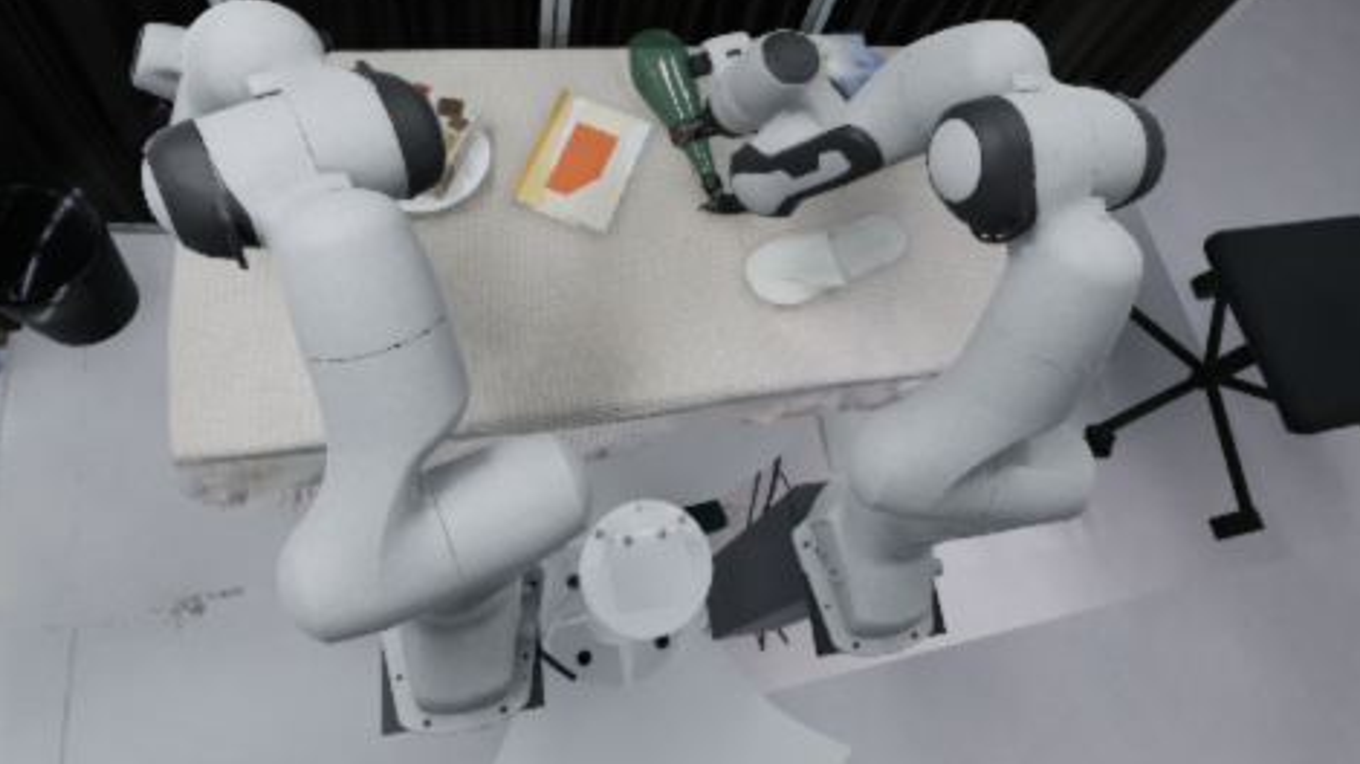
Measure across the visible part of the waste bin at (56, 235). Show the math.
True size ≈ 24.6 cm
Opposite edges: (14, 321), (82, 191)
Size in the image = √((82 − 14)² + (321 − 191)²) = 147 px
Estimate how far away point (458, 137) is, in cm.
126.2
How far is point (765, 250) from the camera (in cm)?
137.4
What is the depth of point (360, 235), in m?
0.649
